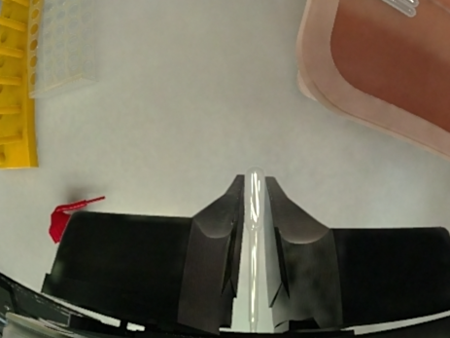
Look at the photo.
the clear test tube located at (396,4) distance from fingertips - 237 millimetres
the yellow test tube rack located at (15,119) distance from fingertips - 296 millimetres
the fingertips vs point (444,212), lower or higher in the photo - higher
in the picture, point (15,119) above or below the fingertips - above
